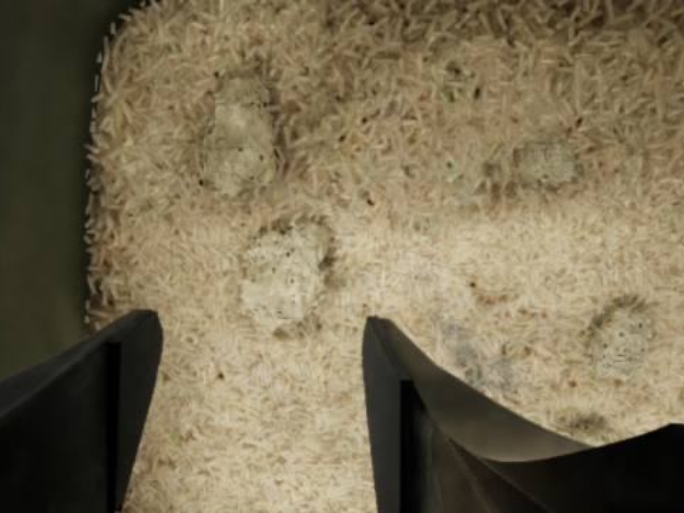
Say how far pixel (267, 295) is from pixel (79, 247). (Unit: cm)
7.1 cm
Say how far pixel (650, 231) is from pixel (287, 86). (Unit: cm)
13.8 cm
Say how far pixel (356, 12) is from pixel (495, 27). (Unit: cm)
4.4 cm
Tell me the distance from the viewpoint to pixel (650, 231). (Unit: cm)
21.0 cm
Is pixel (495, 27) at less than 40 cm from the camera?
yes
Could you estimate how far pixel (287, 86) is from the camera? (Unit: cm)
19.1 cm
